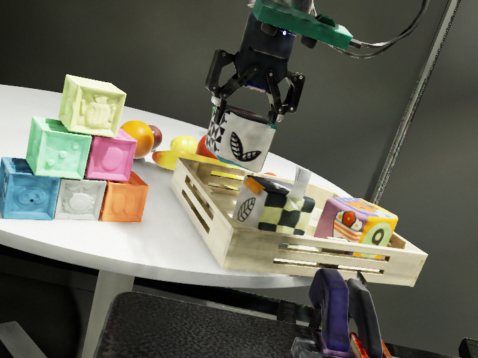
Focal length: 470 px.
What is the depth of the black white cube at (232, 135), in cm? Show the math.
Actual size ≈ 10.1 cm
Opposite edges: (208, 128), (270, 147)
Size in pixels = √((270 − 208)² + (147 − 128)²) = 65 px
Depth = focal length × actual size ÷ size in pixels = 470 × 10.1 ÷ 65 = 73.0 cm
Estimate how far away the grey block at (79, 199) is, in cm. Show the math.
Actual size ≈ 5.3 cm
Opposite edges: (57, 195), (101, 203)
Size in pixels = √((101 − 57)² + (203 − 195)²) = 45 px
Depth = focal length × actual size ÷ size in pixels = 470 × 5.3 ÷ 45 = 55.4 cm
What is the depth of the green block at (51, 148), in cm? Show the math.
Actual size ≈ 7.4 cm
Opposite edges: (27, 144), (88, 154)
Size in pixels = √((88 − 27)² + (154 − 144)²) = 62 px
Depth = focal length × actual size ÷ size in pixels = 470 × 7.4 ÷ 62 = 56.1 cm
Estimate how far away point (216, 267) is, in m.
0.554
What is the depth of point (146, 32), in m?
1.490
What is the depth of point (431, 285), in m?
1.842
